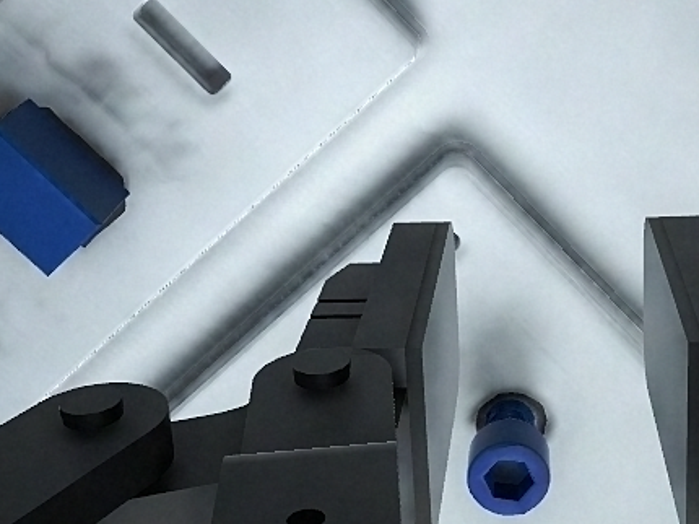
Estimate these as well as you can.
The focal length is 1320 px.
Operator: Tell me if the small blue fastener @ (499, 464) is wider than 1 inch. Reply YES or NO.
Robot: NO
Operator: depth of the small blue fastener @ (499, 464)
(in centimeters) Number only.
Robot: 20.5
